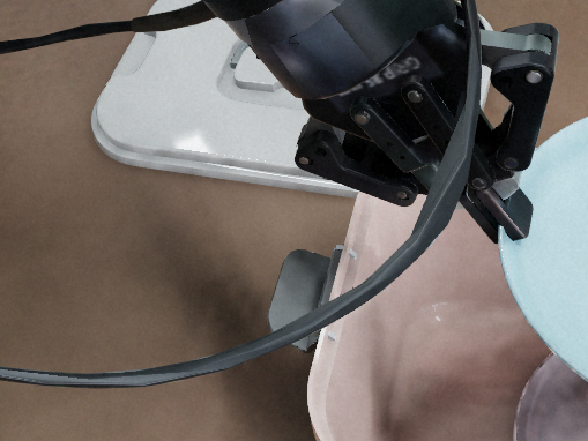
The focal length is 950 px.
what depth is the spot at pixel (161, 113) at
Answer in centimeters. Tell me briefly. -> The camera is 81.2 cm from the spot at pixel (161, 113).
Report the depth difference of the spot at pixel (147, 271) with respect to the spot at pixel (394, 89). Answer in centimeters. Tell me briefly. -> The gap is 33.6 cm.
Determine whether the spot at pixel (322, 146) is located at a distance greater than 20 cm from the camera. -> yes
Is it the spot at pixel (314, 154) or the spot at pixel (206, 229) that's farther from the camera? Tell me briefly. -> Farther: the spot at pixel (206, 229)
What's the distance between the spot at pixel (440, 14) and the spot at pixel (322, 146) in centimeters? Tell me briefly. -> Just about 8.6 cm.
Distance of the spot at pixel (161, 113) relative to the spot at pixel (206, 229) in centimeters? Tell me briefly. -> I'd say 12.5 cm.
